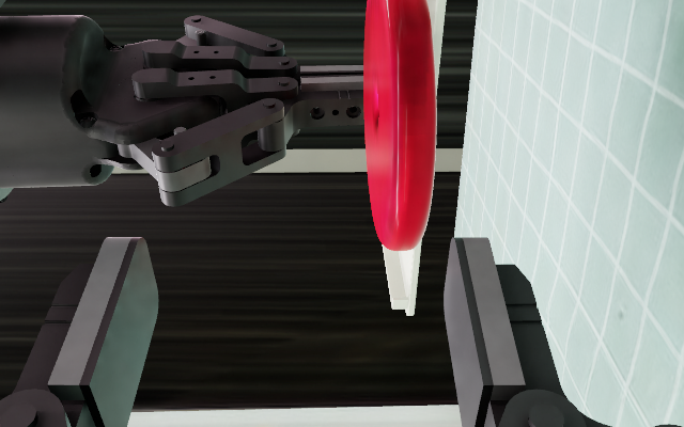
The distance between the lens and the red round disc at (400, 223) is 21.7 centimeters.
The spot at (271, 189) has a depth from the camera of 126.1 centimeters.
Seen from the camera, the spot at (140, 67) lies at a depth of 32.0 centimeters.
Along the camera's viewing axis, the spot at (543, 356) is 12.1 centimeters out.
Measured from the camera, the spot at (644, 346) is 33.5 centimeters away.
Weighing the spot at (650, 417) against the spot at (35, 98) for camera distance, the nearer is the spot at (35, 98).
